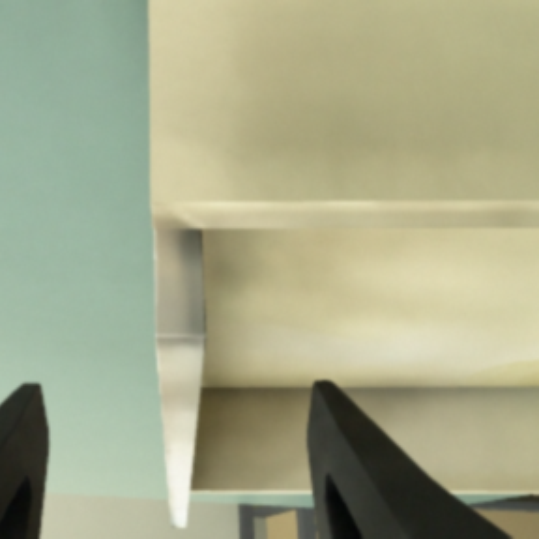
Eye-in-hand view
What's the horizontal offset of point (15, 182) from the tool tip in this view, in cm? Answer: 4.1 centimeters to the left, approximately.
